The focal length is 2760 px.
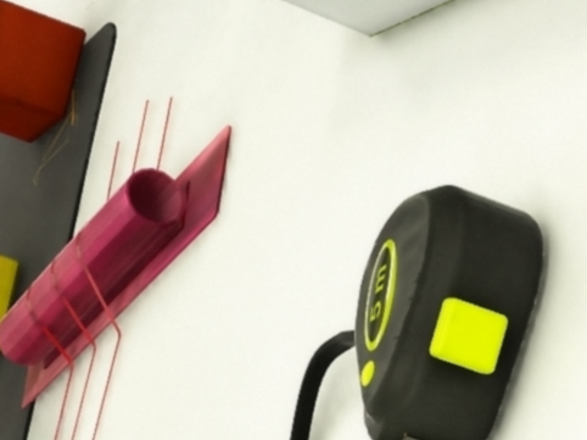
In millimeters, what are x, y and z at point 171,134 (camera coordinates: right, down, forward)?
(-54, -38, 1216)

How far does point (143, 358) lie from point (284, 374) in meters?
0.17

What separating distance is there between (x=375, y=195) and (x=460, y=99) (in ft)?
0.20

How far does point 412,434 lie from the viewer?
813 millimetres

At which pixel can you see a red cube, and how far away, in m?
(32, 85), 1.373 m

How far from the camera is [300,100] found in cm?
107.5

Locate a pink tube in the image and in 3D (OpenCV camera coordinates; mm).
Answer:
(100, 284), at (-83, 28, 1193)

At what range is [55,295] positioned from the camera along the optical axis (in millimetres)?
1210

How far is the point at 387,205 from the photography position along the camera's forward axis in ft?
3.14

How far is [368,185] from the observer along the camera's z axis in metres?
0.98

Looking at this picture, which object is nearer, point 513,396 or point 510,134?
point 513,396

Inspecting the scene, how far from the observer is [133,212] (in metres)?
1.15

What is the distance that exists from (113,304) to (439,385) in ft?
1.36

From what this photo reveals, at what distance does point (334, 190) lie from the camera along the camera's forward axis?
1008 mm

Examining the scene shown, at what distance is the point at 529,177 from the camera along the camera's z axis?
0.86 m

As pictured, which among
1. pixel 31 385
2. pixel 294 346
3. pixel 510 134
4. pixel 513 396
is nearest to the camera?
pixel 513 396

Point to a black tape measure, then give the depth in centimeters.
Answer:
(421, 261), 81.3 centimeters

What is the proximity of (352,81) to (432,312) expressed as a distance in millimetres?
235

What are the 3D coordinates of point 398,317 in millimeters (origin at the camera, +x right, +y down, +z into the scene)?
(31, 29, 815)
